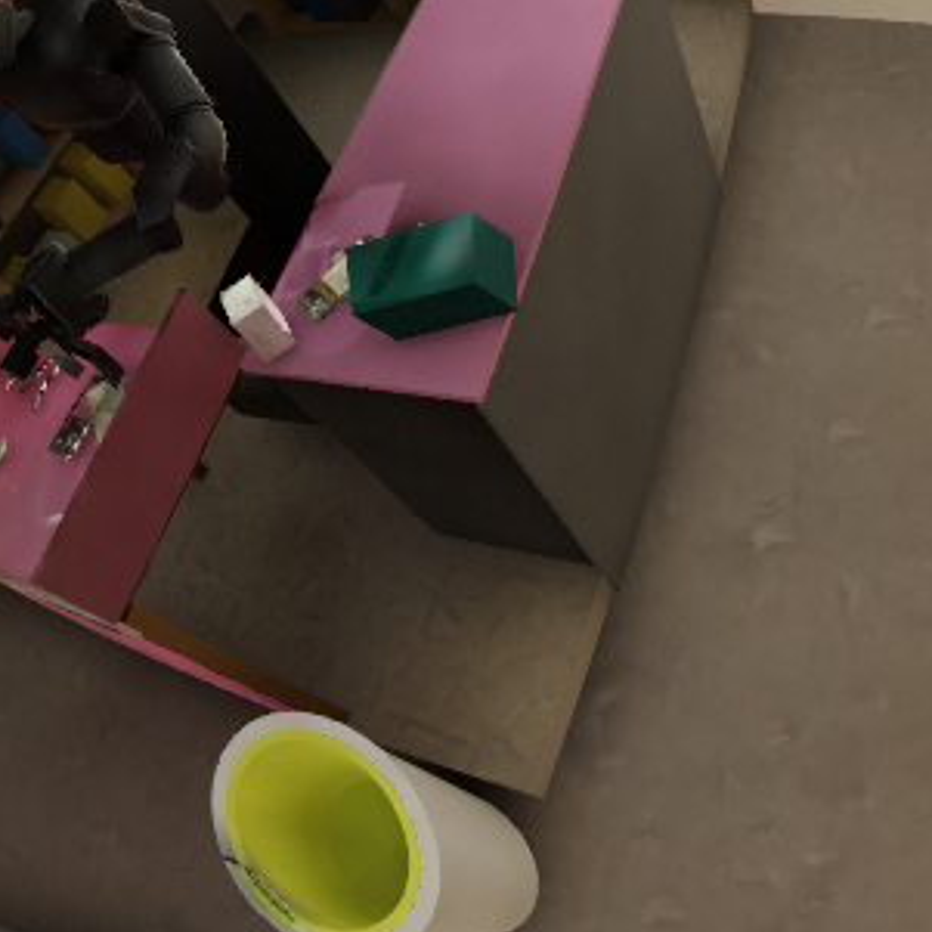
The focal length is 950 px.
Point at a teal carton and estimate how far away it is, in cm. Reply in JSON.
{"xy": [462, 280], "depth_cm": 130.9}
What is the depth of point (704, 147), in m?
2.164
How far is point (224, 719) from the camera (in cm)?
214.6
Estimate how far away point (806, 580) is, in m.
1.740
